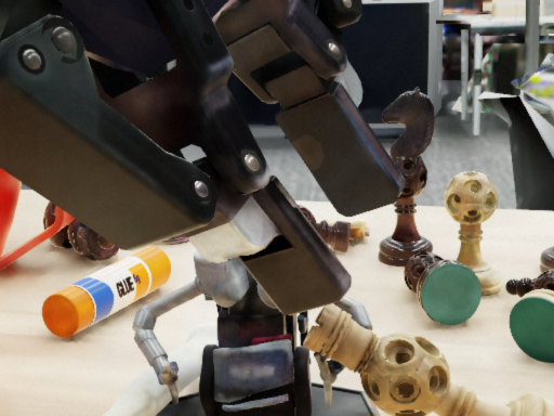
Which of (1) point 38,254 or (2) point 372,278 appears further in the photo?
(1) point 38,254

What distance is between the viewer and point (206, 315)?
48.3 cm

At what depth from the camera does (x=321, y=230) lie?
1.910 feet

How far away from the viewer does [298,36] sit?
0.27 metres

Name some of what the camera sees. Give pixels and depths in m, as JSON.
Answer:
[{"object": "orange glue stick", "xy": [122, 274], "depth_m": 0.484}]

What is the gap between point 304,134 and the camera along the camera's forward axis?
0.29 meters

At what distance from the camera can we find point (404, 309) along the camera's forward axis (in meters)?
0.49

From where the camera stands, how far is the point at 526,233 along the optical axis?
0.62 meters

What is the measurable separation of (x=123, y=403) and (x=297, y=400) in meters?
0.06

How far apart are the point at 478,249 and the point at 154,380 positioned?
0.706 ft

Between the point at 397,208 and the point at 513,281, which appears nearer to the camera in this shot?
the point at 513,281

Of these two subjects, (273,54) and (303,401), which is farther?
(303,401)

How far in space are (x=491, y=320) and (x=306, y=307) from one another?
8.75 inches

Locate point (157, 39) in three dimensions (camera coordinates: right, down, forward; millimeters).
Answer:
(-27, -38, 241)

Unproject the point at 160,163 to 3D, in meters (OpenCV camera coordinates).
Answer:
(-0.025, -0.009, 0.225)

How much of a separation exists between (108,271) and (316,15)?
9.18 inches

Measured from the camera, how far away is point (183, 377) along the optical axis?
36.4 cm

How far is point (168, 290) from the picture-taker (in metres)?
0.52
